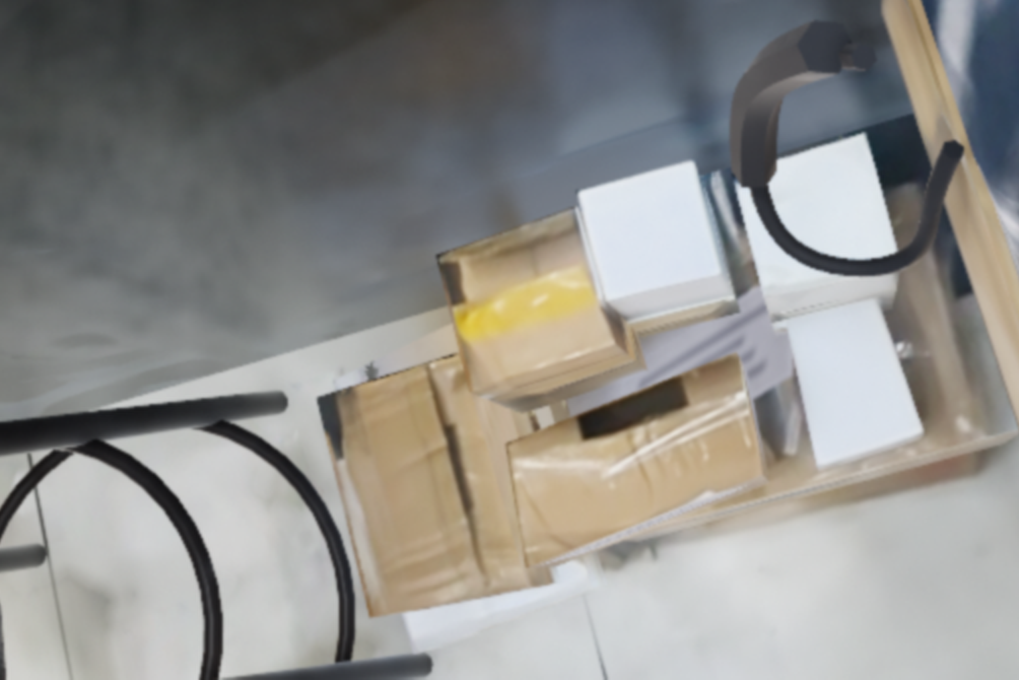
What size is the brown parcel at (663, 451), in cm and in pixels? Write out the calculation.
Actual span ≈ 18.6 cm
Edge pixels: (516, 510), (756, 415)
Span in the image = √((756 - 516)² + (510 - 415)²) = 258 px
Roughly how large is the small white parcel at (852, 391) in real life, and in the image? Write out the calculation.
Actual span ≈ 11.0 cm
Edge pixels: (827, 311), (872, 454)
Span in the image = √((872 - 827)² + (454 - 311)²) = 150 px
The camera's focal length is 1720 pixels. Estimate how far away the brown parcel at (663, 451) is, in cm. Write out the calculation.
Distance = focal length · actual span / span in the image = 1720 · 18.6 / 258 = 124.0 cm
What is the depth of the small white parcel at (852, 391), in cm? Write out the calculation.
Distance = focal length · actual span / span in the image = 1720 · 11.0 / 150 = 126.1 cm
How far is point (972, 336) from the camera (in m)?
1.34
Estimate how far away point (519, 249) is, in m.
1.22
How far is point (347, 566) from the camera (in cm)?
149.9
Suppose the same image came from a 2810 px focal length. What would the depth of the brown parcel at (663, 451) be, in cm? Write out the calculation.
Distance = focal length · actual span / span in the image = 2810 · 18.6 / 258 = 202.6 cm
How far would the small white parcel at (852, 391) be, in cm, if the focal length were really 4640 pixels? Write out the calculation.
Distance = focal length · actual span / span in the image = 4640 · 11.0 / 150 = 340.3 cm
